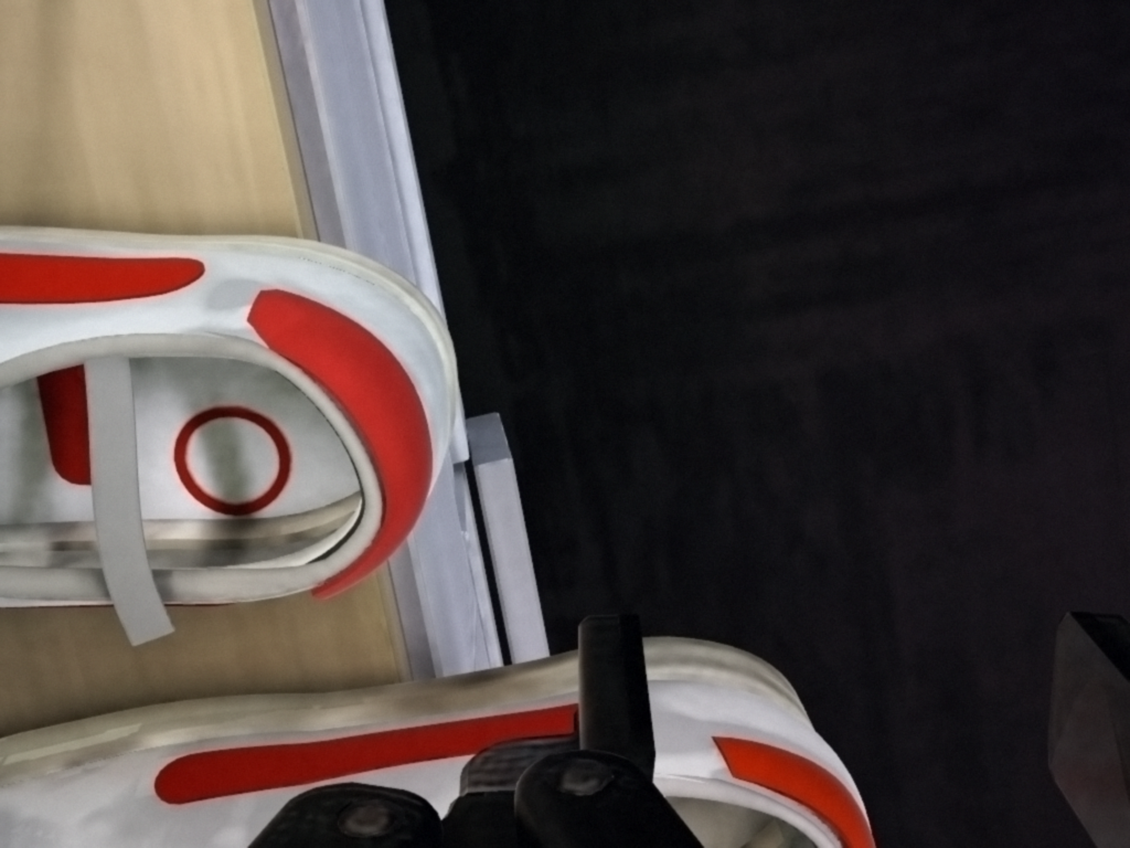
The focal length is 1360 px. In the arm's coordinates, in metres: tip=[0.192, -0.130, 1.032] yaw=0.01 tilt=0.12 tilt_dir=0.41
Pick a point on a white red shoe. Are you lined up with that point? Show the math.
White red shoe: pixel (128, 486)
Spot straight below the gripper: (483, 190)
Offset right in the image ≈ -0.102 m
Offset up in the image ≈ 0.003 m
Image right, in the arm's axes = (cos(yaw), sin(yaw)) = (cos(0.01), sin(0.01)) = (1.000, 0.010)
Image up, in the arm's axes = (-sin(yaw), cos(yaw)) = (-0.010, 1.000)
Move = offset right * image right + offset up * image up = -0.102 * (1.000, 0.010) + 0.003 * (-0.010, 1.000) = (-0.102, 0.002) m
Goal = tip + move = (0.192, -0.130) + (-0.102, 0.002) = (0.090, -0.128) m
Distance to move = sqrt((-0.102)^2 + 0.002^2) = 0.102 m
Lined up (within 0.02 m)? 0.102 >= 0.02, so no
